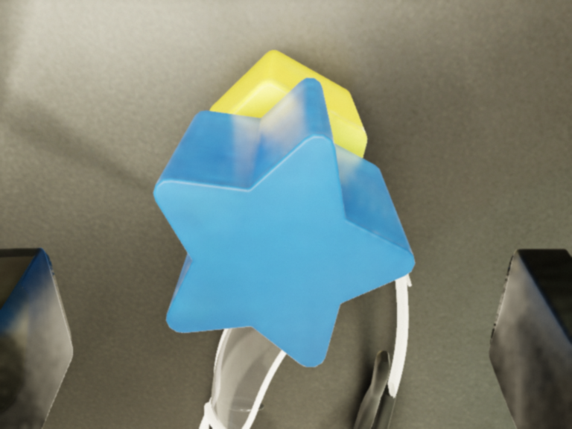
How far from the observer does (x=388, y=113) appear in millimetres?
162

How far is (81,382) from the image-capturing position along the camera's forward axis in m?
0.21

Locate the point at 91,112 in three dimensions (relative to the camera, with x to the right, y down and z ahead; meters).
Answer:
(-0.056, -0.029, 0.163)

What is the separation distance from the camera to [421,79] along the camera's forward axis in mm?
158

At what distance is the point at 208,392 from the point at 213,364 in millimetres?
13

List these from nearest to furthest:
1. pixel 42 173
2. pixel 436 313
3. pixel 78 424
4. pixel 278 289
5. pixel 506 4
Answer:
1. pixel 278 289
2. pixel 506 4
3. pixel 42 173
4. pixel 436 313
5. pixel 78 424

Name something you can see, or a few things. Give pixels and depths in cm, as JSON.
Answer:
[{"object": "blue block", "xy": [261, 185], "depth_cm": 8.6}]

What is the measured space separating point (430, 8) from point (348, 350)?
0.11 metres

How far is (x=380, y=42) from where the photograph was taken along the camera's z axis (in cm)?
15.4

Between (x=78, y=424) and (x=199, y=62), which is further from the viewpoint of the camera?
(x=78, y=424)

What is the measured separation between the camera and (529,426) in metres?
0.07

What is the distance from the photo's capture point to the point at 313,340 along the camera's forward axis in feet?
0.32

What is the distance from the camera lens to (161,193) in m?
0.09

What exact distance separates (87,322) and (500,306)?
0.494 ft

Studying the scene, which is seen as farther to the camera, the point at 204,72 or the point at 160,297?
the point at 160,297

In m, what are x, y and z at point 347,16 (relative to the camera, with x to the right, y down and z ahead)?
(0.016, -0.053, 0.151)

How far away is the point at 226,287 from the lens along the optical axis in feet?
0.31

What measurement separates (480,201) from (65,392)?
0.527 feet
